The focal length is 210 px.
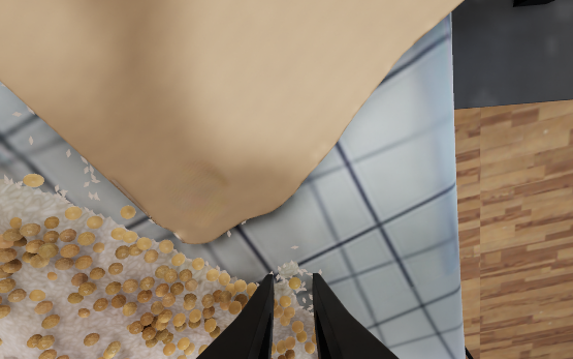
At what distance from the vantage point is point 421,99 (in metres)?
0.083

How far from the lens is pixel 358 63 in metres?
0.077

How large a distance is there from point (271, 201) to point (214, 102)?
0.045m

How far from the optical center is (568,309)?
1058 millimetres

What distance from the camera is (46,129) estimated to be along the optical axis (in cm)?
9.3

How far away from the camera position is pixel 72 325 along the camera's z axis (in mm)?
112

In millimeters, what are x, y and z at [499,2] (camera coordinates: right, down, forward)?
(521, -431, 483)

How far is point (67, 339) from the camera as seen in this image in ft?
0.368

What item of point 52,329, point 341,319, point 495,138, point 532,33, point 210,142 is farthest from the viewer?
point 495,138

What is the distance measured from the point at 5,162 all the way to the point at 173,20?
9.9 centimetres

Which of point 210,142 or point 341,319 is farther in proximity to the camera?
point 210,142

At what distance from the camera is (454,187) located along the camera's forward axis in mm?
96

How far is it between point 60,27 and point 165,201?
0.070 meters

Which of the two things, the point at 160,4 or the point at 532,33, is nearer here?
the point at 160,4

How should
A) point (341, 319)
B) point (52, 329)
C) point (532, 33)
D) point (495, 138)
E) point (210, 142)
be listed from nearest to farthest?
point (341, 319) → point (210, 142) → point (52, 329) → point (532, 33) → point (495, 138)

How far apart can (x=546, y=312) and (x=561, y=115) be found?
41.06 inches

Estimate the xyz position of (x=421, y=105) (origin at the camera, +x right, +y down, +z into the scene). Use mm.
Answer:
(56, -31, 84)

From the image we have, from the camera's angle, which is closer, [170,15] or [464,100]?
[170,15]

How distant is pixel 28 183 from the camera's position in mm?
95

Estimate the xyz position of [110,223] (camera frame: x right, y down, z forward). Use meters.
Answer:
(-0.082, 0.021, 0.105)

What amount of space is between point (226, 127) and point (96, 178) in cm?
6.6

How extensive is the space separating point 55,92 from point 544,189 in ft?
4.734

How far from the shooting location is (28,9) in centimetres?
7.5
